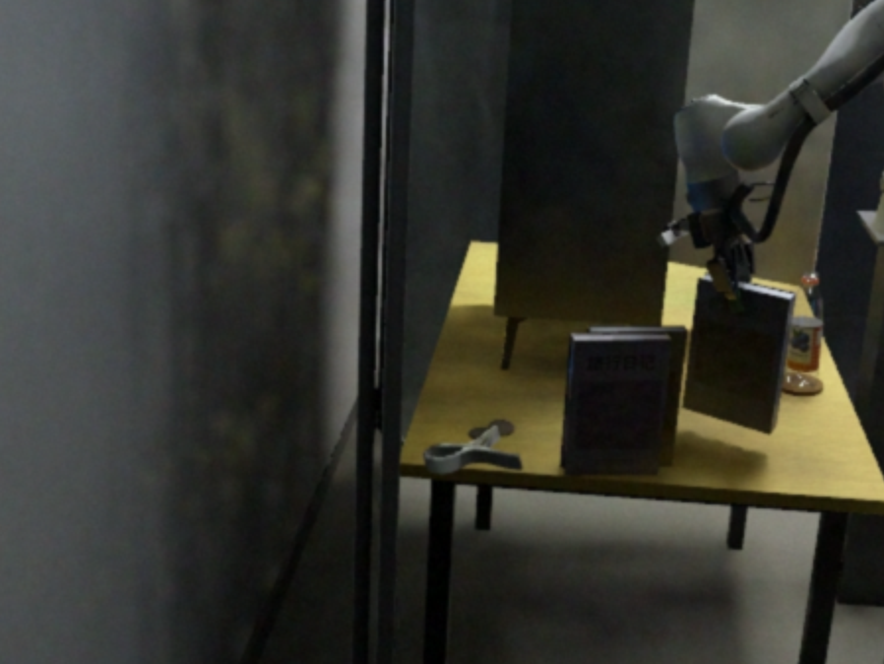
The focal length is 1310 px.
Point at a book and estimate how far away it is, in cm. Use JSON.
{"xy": [751, 349], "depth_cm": 219.1}
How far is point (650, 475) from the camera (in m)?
2.133
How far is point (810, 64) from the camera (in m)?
2.560
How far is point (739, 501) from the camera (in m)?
2.117
